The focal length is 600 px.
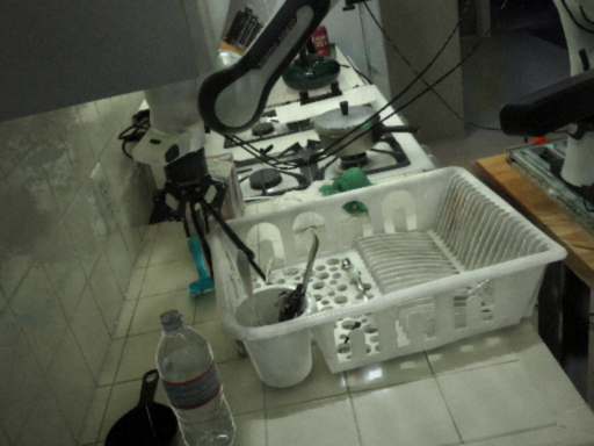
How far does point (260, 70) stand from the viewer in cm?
87.3

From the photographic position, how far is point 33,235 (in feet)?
2.51

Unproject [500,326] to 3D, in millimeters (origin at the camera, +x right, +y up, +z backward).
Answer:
(275, -140, -811)

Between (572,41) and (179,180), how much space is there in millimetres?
716

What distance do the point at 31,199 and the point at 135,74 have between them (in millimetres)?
410

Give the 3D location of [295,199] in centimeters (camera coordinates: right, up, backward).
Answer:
(-0.4, 5.2, -130.1)

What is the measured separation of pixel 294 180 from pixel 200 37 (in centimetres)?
106.2

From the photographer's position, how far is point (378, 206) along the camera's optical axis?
1033mm

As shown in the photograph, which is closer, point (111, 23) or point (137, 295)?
point (111, 23)

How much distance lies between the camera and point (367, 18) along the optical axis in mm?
2633

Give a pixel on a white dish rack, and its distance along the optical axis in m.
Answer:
(524, 251), 0.810 m

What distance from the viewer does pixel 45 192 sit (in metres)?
0.83

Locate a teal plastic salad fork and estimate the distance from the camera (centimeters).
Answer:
(195, 288), 104.4 centimeters

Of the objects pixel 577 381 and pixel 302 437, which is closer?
pixel 302 437

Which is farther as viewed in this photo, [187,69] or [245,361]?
[245,361]

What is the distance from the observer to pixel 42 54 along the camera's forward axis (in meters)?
0.44

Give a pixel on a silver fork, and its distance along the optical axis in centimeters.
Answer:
(357, 280), 94.2 centimeters

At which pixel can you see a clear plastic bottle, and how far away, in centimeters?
(200, 395), 66.1 centimeters

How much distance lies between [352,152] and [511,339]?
0.71 m

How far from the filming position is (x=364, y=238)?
3.399 ft

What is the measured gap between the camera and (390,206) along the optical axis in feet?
3.95
